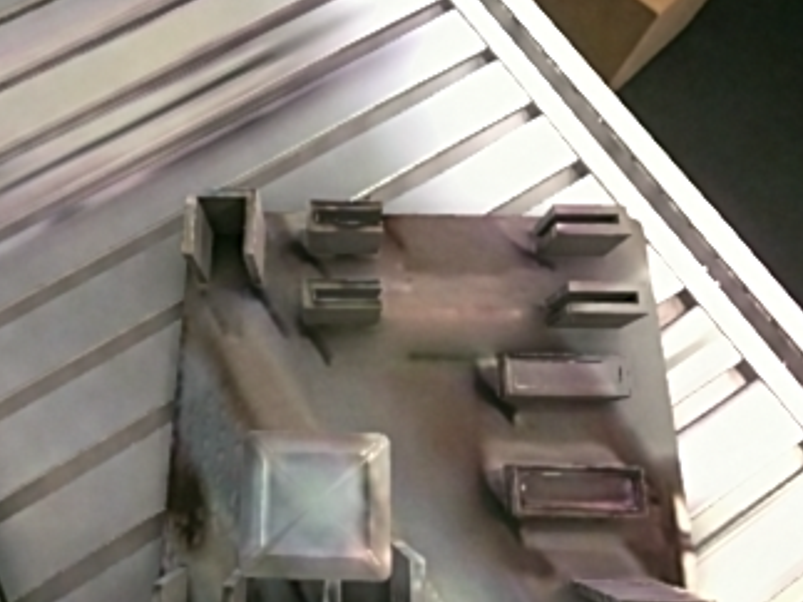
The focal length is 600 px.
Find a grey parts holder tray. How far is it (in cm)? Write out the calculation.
Location: (443, 424)
Endpoints: (171, 444), (678, 455)
Size in the image = √((678 − 171)² + (455 − 444)²) = 507 px
True size ≈ 21.9 cm
Depth = focal length × true size / size in the image = 600 × 21.9 / 507 = 25.9 cm
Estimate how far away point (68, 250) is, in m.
0.29
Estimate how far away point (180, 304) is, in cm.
29.4
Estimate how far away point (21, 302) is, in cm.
29.4
